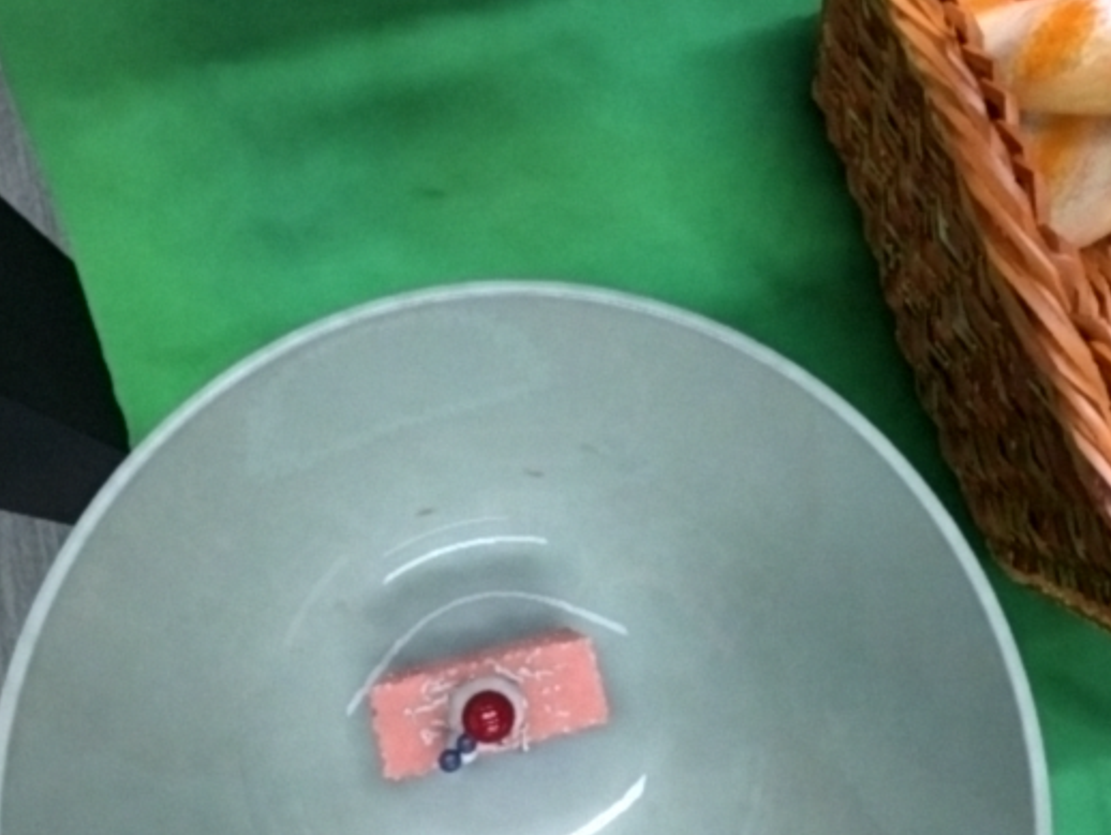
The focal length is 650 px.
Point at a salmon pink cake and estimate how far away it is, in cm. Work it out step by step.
Location: (524, 675)
Opposite edges: (376, 733), (600, 676)
Span in pixels = √((600 − 376)² + (733 − 676)²) = 231 px
True span ≈ 6.3 cm
Distance from the camera = focal length × true span / span in pixels = 650 × 6.3 / 231 = 17.7 cm
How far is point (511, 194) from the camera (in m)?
0.258
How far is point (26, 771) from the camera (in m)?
0.124
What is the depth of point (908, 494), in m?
0.135
